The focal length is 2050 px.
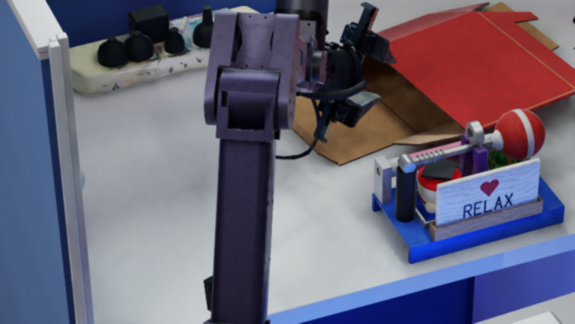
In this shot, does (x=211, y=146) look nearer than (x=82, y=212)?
No

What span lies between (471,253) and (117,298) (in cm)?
41.6

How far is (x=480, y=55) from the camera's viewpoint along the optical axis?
2599 mm

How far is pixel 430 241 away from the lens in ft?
7.788

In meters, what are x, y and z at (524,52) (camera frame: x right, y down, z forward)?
(0.301, -0.139, 2.604)

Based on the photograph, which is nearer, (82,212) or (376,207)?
(82,212)

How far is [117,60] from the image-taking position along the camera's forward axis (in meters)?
2.636

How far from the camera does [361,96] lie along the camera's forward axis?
250.3 centimetres

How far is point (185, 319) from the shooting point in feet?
7.577

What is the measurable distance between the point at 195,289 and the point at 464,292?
1038mm

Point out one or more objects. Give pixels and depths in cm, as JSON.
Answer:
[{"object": "blue stand", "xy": [456, 236], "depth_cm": 238.3}, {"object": "sign", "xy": [463, 202], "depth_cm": 236.0}]

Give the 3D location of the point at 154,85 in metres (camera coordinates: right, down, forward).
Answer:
(-0.173, -0.099, 2.669)

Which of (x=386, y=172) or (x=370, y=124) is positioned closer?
(x=386, y=172)

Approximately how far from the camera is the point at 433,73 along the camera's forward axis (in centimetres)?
256.8

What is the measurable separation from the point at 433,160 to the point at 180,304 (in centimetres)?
33.5

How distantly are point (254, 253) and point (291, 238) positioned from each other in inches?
14.71

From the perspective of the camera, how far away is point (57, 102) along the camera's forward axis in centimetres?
200.6

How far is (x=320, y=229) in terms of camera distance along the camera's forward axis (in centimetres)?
243.4
